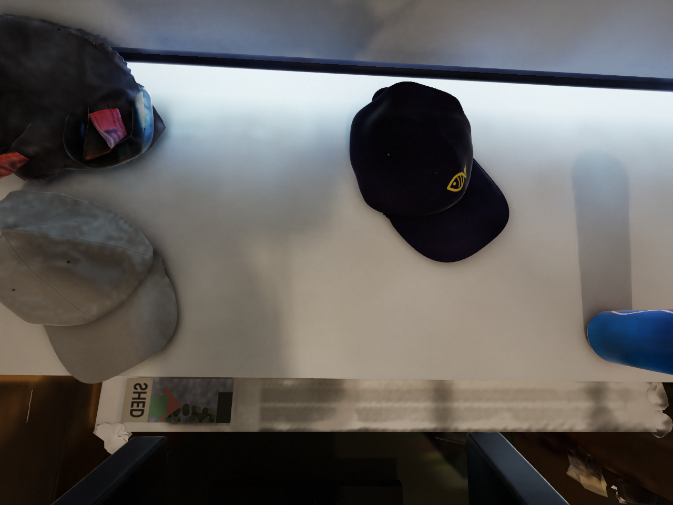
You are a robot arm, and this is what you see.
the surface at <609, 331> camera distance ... 37 cm
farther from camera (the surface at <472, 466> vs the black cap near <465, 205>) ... the black cap near <465, 205>
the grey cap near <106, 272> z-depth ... 33 cm
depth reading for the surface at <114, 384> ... 50 cm
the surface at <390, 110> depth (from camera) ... 37 cm
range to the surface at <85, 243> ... 31 cm
